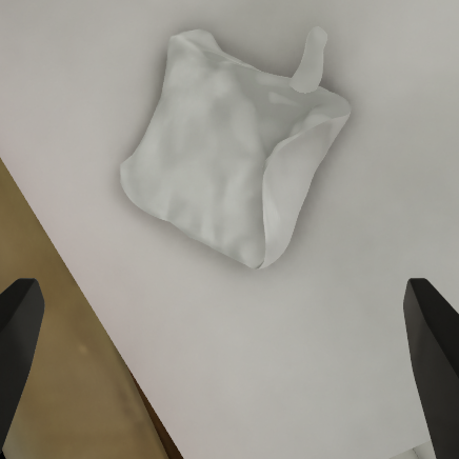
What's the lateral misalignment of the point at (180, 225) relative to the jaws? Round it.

4 centimeters to the left.

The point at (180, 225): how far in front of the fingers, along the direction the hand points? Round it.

Roughly 13 centimeters.

